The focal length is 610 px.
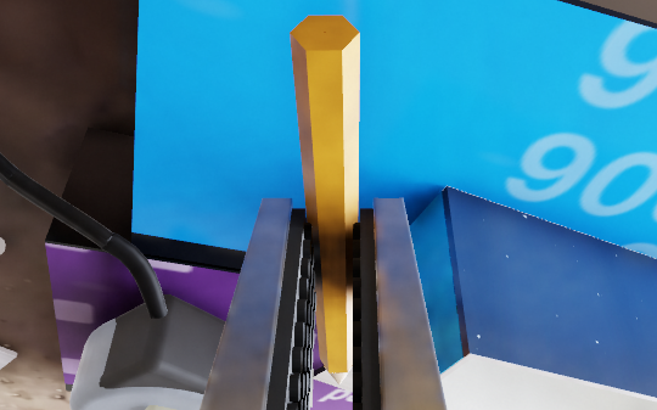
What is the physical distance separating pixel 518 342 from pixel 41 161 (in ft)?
0.51

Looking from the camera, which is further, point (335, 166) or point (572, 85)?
point (572, 85)

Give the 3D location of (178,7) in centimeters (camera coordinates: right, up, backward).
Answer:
(-2.5, 3.3, -10.7)

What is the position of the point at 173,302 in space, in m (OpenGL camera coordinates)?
(-0.043, -0.027, -0.173)

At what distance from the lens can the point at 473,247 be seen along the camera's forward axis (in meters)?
0.13

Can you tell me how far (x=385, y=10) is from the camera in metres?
0.11

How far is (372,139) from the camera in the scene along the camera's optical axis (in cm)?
12.9

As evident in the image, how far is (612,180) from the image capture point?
13.7 cm

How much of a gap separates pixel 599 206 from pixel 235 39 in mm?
92

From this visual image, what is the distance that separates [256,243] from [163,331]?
3.71 inches

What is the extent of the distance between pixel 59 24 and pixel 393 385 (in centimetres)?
13.8

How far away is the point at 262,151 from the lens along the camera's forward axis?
132mm

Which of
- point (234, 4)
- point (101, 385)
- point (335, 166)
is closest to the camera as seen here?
point (335, 166)

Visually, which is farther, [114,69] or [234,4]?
[114,69]

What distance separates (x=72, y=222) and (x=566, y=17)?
0.12 metres

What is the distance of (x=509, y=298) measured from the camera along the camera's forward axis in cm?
12.5

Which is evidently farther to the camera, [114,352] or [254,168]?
[114,352]

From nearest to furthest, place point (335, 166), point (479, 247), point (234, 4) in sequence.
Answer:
point (335, 166)
point (234, 4)
point (479, 247)

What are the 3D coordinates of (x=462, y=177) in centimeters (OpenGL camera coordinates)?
(3.0, 0.6, -13.7)

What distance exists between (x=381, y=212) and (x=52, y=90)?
0.414ft

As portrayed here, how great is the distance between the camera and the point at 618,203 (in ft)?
0.47

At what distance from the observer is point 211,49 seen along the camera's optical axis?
0.371 ft

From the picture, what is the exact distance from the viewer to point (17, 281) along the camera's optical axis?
0.25 metres
